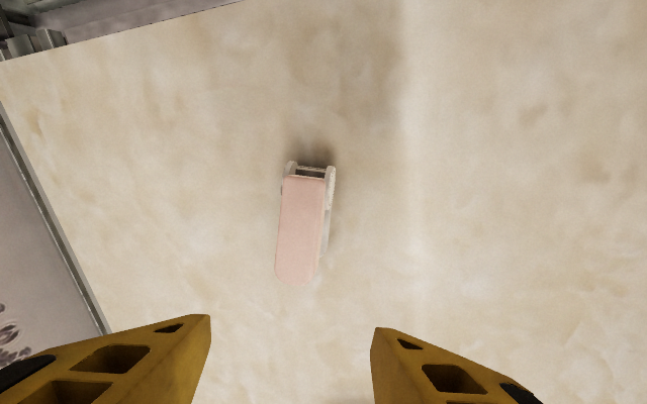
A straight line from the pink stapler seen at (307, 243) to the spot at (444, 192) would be 9 centimeters long.
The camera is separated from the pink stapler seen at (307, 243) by 15 centimeters.
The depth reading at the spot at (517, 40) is 13 centimeters.
